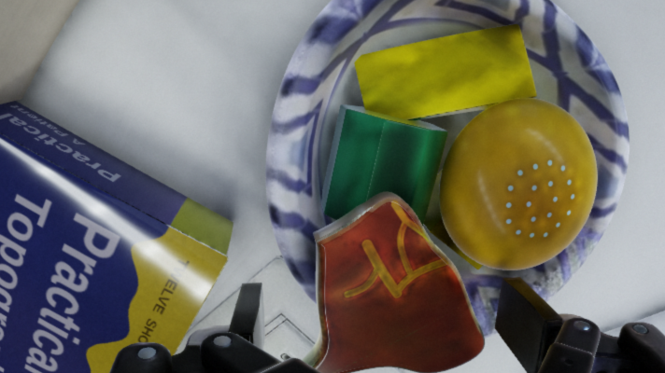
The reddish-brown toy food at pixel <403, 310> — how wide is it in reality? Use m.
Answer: approx. 0.053 m
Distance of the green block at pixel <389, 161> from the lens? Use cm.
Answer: approx. 15.0 cm
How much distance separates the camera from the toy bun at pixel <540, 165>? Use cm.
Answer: approx. 14.2 cm
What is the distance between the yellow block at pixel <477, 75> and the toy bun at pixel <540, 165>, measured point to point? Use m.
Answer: approx. 0.040 m
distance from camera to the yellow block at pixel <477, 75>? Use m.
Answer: approx. 0.152 m
